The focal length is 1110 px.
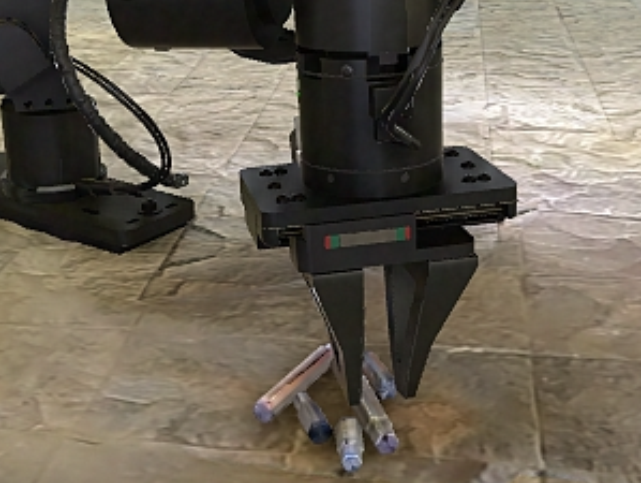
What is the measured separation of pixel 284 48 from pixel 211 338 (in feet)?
0.55

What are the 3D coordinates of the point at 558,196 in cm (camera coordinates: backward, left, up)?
(-78.0, -16.5, 3.1)

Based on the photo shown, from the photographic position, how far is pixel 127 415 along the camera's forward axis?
496 millimetres

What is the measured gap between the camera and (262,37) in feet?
1.43

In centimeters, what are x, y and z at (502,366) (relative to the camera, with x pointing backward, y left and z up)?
(-53.9, -8.7, -6.0)

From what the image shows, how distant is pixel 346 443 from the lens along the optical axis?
18.03 inches

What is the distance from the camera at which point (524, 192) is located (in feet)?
2.57

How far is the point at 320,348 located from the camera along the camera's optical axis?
0.54 metres

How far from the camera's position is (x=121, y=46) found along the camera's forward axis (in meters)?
1.27

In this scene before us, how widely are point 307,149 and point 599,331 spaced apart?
0.723 ft

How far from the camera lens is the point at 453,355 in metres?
0.55

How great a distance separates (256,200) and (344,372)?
87mm

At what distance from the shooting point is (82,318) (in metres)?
0.59

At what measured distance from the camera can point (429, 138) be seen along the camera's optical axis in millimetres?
428

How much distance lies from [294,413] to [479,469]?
89 mm

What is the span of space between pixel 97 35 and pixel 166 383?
2.964 ft

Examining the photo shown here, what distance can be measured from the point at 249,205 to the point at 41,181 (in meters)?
0.30

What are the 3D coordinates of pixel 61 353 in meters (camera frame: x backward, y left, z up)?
(-0.552, 0.131, -0.056)
